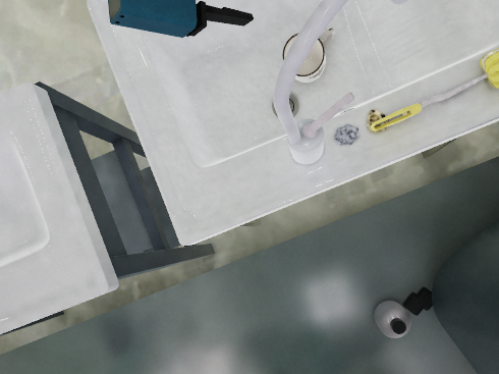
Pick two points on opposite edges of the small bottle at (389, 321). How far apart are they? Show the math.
Actual size: about 8.5 cm
Edge pixels: (381, 331), (404, 307)
Apparent size = sqrt((404 - 381)^2 + (331 - 307)^2) = 33 px
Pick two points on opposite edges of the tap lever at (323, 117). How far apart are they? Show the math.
Actual size: about 8.5 cm
Edge pixels: (304, 135), (351, 92)
Apparent size = sqrt((351 - 304)^2 + (135 - 92)^2) = 64 px
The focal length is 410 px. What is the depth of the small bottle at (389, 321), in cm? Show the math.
Depth = focal length * actual size / apparent size = 410 * 8.5 / 33 = 105.6 cm
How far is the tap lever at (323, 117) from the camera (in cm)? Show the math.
Depth = focal length * actual size / apparent size = 410 * 8.5 / 64 = 54.5 cm
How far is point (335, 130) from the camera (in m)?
0.69
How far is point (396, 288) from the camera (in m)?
1.15
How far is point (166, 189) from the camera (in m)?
0.70
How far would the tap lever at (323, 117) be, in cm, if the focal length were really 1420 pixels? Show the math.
Depth = focal length * actual size / apparent size = 1420 * 8.5 / 64 = 188.6 cm
